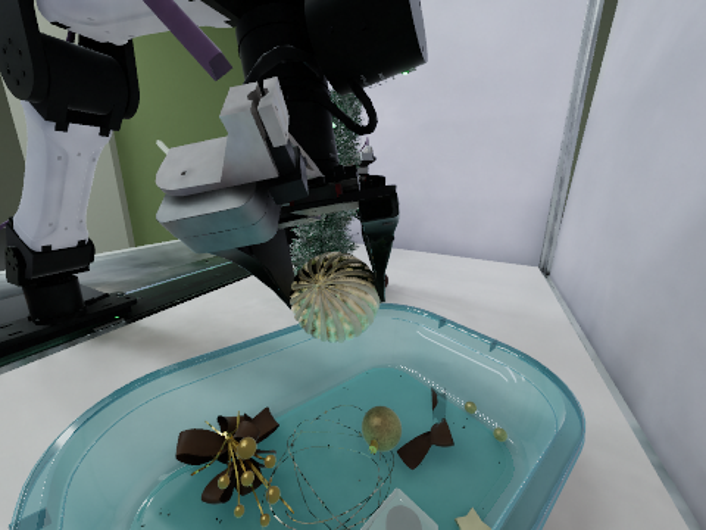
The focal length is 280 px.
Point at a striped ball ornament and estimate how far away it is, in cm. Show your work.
Pixel: (330, 280)
Endpoints: (334, 252), (334, 343)
Apparent size = 343 − 252 = 91 px
Actual size ≈ 7.4 cm
Depth = focal length × actual size ÷ apparent size = 280 × 7.4 ÷ 91 = 22.8 cm
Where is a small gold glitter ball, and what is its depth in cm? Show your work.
Pixel: (390, 423)
Endpoints: (361, 430), (401, 430)
Apparent size = 401 − 361 = 40 px
Actual size ≈ 3.7 cm
Depth = focal length × actual size ÷ apparent size = 280 × 3.7 ÷ 40 = 25.9 cm
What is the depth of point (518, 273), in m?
0.840
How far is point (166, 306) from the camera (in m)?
0.569
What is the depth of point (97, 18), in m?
0.242
